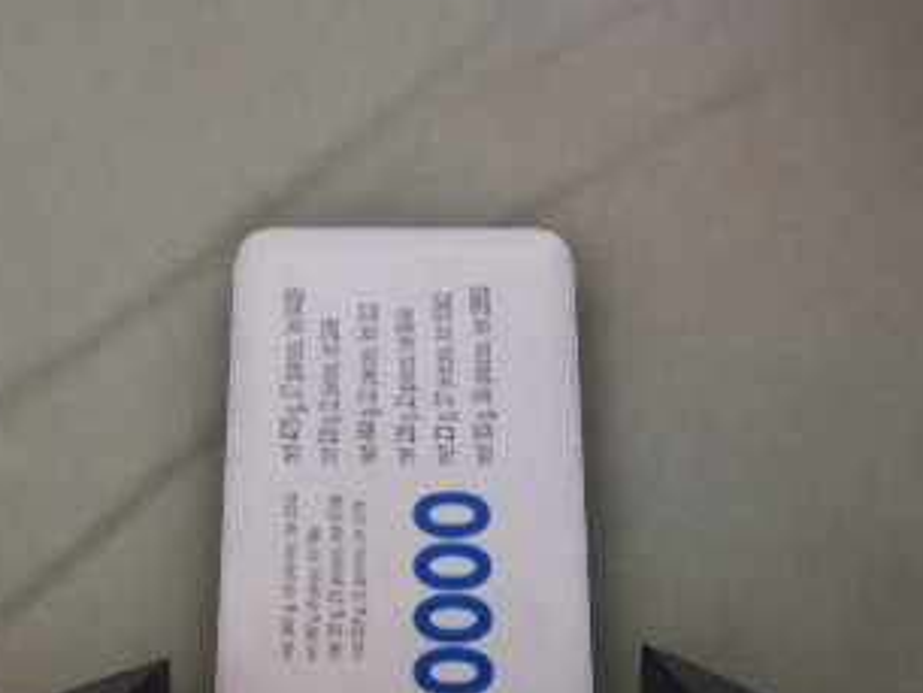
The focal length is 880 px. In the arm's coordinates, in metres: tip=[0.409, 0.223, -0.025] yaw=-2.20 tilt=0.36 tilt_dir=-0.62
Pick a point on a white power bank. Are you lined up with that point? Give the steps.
White power bank: pixel (434, 361)
Where the gripper would land: (402, 669)
Gap right in the picture ≈ 0.006 m
Gap up in the picture ≈ 0.053 m
Picture right, in the arm's axes = (cos(yaw), sin(yaw)) = (cos(-2.20), sin(-2.20)) = (-0.589, -0.808)
Picture up, in the arm's axes = (-sin(yaw), cos(yaw)) = (0.808, -0.589)
Move = gap right · picture right + gap up · picture up = 0.006 · (-0.589, -0.808) + 0.053 · (0.808, -0.589) = (0.039, -0.036) m
Goal = tip + move = (0.409, 0.223) + (0.039, -0.036) = (0.448, 0.187) m
Length of the move = √(0.039² + (-0.036)²) = 0.053 m
Lined up (within 0.02 m)? 0.053 ≥ 0.02, so no
